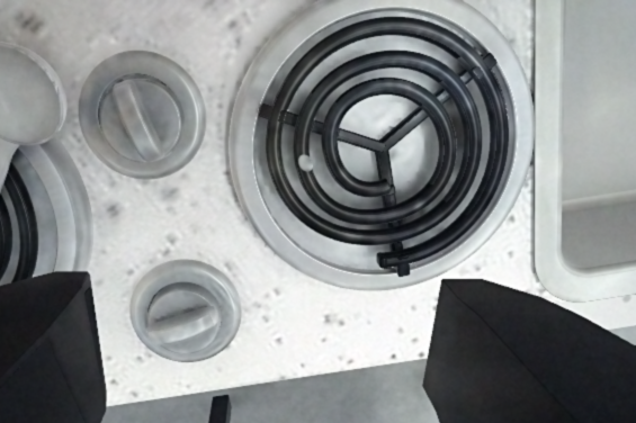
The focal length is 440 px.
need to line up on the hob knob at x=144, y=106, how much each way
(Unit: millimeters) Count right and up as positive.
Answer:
[-53, 19]
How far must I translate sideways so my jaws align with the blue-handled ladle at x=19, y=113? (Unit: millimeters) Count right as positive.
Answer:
-102
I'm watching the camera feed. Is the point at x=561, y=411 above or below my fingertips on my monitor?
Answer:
below
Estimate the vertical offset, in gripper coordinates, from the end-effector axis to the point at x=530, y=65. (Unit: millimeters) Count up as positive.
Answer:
34
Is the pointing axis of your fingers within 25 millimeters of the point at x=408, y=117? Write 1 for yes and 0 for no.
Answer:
0
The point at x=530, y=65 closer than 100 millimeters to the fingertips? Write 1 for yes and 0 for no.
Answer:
0
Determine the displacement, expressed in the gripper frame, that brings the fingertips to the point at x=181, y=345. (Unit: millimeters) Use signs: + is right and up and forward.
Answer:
[-45, -92, 113]
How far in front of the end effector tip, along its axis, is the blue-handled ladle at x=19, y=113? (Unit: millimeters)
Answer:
119
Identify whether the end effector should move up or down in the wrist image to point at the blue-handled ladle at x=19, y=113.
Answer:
up
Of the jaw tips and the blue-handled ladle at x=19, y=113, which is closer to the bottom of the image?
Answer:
the jaw tips
